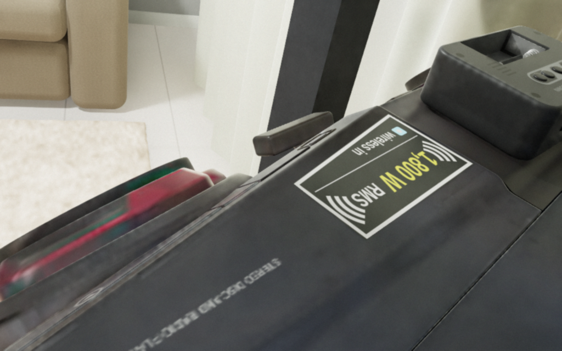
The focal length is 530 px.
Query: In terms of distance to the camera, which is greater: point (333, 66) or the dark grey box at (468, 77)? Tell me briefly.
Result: point (333, 66)
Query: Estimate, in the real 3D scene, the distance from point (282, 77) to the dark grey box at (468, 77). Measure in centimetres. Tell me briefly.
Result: approx 34.0 cm
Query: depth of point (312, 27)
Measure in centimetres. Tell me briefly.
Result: Estimated at 49.6 cm.
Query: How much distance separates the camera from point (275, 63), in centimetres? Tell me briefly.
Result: Its depth is about 126.0 cm.
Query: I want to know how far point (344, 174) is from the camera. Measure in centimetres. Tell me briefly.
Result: Estimated at 18.5 cm.
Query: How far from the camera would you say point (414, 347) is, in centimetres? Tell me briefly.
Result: Somewhere near 13.9 cm.
